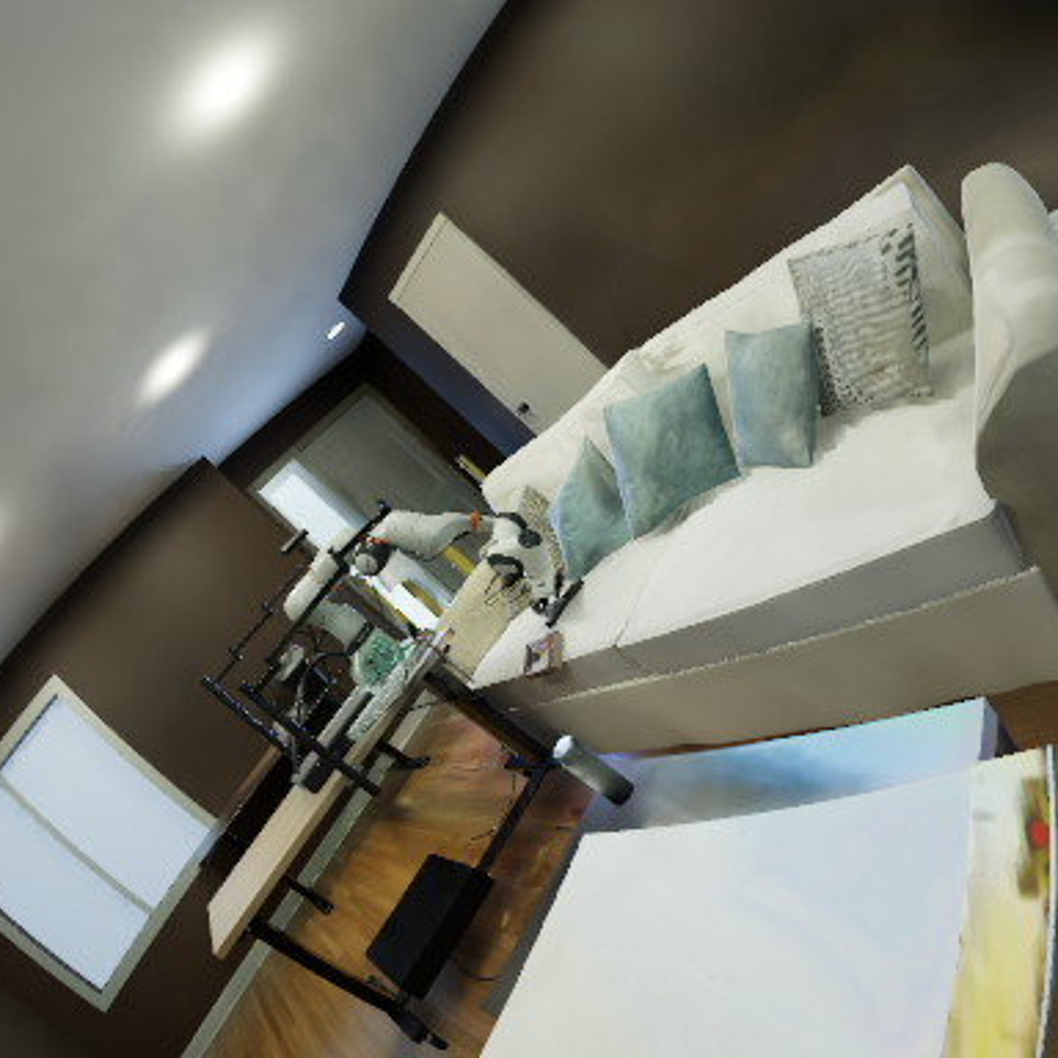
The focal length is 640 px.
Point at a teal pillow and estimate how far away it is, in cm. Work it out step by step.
Position in the image: (786, 439)
Opposite edges: (768, 330), (778, 468)
Span in the image = √((778 - 768)² + (468 - 330)²) = 138 px
Actual span ≈ 32.4 cm
Depth = focal length · actual span / span in the image = 640 · 32.4 / 138 = 150.3 cm
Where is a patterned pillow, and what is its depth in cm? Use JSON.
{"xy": [872, 345], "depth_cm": 118.3}
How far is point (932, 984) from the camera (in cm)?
44.2
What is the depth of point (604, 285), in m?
3.21
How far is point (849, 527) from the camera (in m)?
1.06
